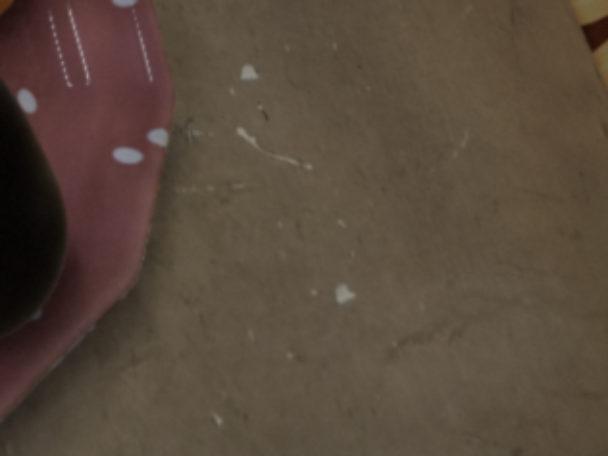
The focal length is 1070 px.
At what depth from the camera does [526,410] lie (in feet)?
1.200

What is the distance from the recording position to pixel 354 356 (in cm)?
31.2

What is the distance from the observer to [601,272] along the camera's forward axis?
17.04 inches

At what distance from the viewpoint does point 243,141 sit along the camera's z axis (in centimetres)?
30.7

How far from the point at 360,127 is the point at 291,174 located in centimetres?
4.2

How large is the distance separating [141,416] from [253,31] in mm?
130

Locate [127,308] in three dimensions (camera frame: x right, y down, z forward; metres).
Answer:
(-0.043, 0.020, 0.258)

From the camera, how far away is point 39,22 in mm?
251

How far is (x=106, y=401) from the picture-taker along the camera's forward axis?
24.5cm

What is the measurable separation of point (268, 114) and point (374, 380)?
0.274 feet

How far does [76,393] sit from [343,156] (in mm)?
132

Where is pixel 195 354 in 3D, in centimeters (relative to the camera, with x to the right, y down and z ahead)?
(-2.7, 3.2, 26.9)

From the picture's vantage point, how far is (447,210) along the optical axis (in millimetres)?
370

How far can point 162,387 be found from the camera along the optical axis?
0.258m

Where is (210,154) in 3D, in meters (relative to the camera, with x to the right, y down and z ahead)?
(-0.026, -0.020, 0.295)

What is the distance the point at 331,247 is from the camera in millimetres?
320

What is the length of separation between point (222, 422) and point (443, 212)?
13.2 cm
